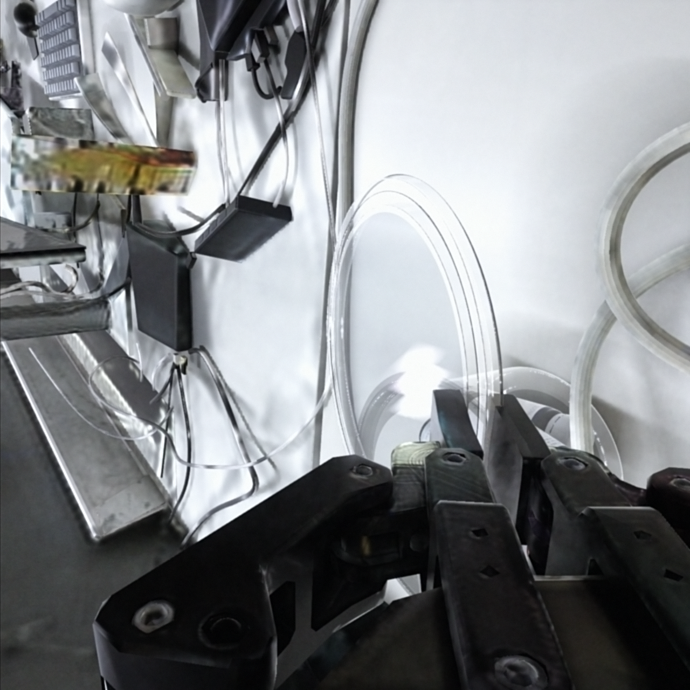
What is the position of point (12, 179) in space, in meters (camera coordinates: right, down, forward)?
(-0.314, -0.157, 0.611)

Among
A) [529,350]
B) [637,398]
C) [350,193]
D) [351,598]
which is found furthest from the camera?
[350,193]

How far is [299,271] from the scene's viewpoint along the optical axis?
1.731 feet

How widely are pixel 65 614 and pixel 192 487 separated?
0.203 meters

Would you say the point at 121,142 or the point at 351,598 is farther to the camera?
the point at 121,142

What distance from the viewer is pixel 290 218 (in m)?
0.522

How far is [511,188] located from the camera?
334 mm

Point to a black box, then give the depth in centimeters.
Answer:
(229,227), 53.3 centimeters

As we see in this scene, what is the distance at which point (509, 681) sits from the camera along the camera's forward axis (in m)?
0.069

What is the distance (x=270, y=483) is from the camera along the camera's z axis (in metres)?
0.642

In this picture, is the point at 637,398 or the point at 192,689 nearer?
the point at 192,689

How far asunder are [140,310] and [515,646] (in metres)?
0.759

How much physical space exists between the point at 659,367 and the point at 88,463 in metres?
0.937

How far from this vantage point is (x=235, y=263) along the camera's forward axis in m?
0.629

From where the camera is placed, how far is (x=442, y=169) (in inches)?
14.72

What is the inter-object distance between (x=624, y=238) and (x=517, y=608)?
24.4 centimetres

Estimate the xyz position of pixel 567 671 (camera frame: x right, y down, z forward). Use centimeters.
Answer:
(2.4, 3.6, 7.1)

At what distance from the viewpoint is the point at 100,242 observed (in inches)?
39.82
